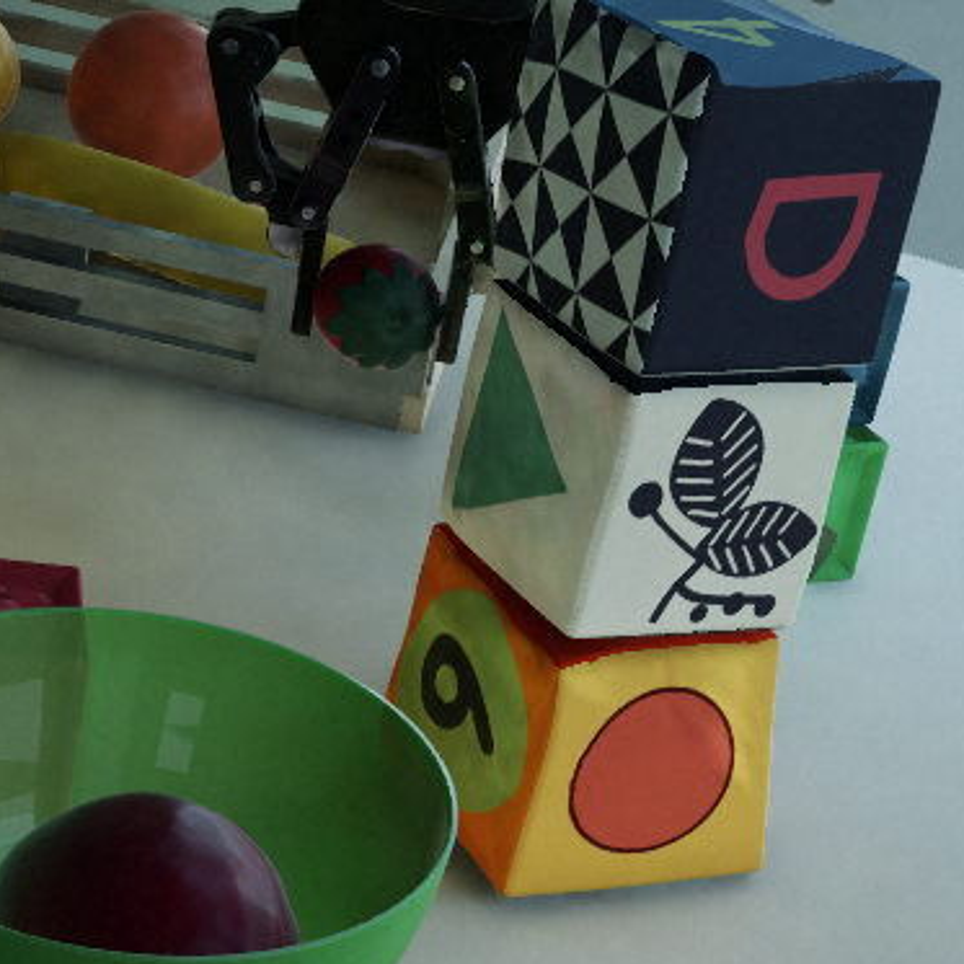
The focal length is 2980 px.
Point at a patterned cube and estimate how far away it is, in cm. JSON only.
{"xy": [753, 246], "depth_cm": 75.6}
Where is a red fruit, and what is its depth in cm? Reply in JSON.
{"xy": [352, 295], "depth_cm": 99.1}
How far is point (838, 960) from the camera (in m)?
0.845
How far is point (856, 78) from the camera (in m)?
0.755
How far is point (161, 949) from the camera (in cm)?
65.9
